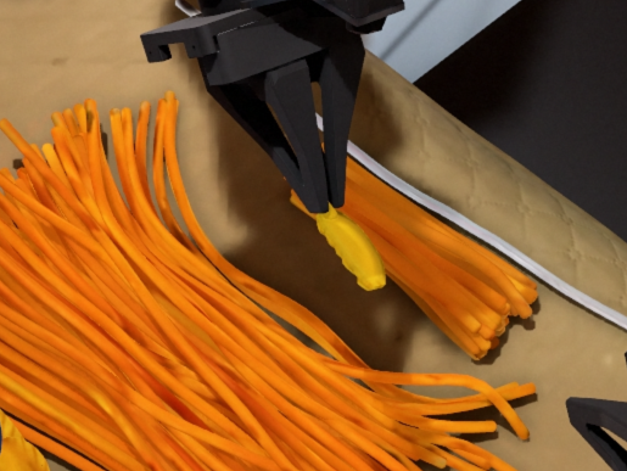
| the orange strands seen at (93, 225) compared to the yellow petal seen at (329, 225), nearer | yellow petal |
| farther one between the thin white rod seen at (564, 287) and pixel (326, 233) | thin white rod seen at (564, 287) |
| depth at pixel (177, 295) (cm) | 120.2 |
| pixel (127, 315) camera depth (cm) | 121.8 |
